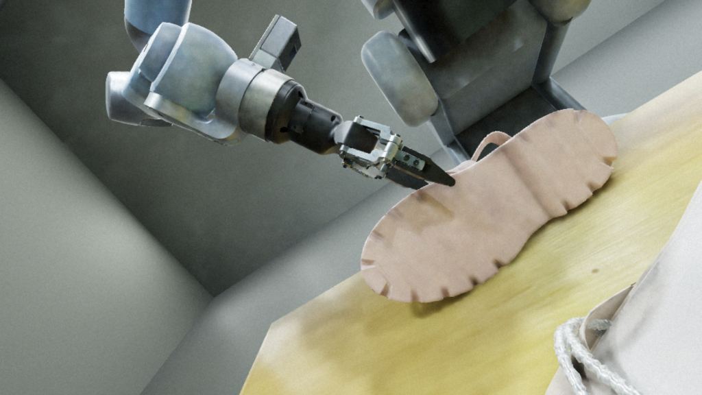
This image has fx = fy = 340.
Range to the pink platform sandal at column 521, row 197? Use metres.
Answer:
0.348 meters.
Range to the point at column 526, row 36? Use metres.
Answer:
0.429 meters.
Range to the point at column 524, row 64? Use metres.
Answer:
0.487 meters.
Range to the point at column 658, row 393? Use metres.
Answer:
0.169 meters.
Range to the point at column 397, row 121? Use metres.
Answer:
2.253 meters.
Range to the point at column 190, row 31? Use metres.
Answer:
0.330 meters.
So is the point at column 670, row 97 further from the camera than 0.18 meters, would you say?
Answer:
Yes.
